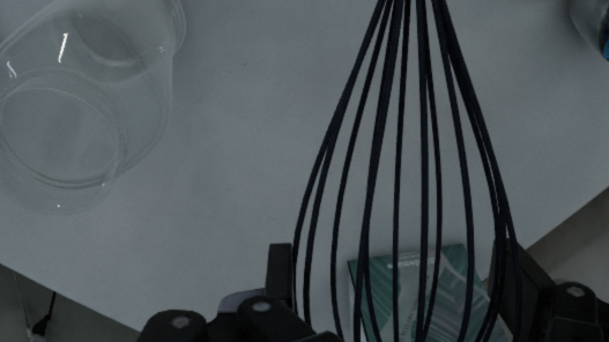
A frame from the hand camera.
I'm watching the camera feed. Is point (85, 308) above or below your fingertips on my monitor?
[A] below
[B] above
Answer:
[A]
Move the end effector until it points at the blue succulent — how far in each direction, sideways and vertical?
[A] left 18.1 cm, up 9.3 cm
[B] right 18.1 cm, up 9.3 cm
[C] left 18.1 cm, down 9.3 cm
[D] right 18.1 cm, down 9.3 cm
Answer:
[B]
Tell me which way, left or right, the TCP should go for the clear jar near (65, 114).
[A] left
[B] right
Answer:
[A]
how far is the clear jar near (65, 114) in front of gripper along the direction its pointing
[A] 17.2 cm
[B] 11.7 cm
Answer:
[B]
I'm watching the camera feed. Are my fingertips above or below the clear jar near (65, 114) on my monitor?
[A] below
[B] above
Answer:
[A]
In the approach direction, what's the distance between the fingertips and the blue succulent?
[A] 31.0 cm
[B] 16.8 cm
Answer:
[B]
